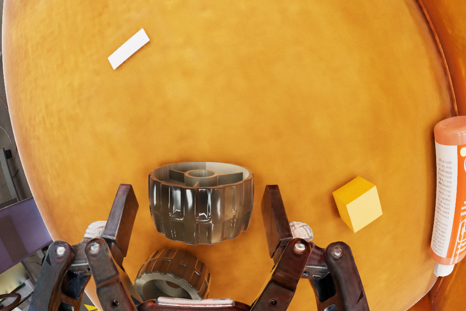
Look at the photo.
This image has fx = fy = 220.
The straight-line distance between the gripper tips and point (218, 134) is 38mm.
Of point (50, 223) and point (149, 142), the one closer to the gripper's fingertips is point (149, 142).
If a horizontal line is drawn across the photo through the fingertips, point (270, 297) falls below it.
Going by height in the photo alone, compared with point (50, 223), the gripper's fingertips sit higher.
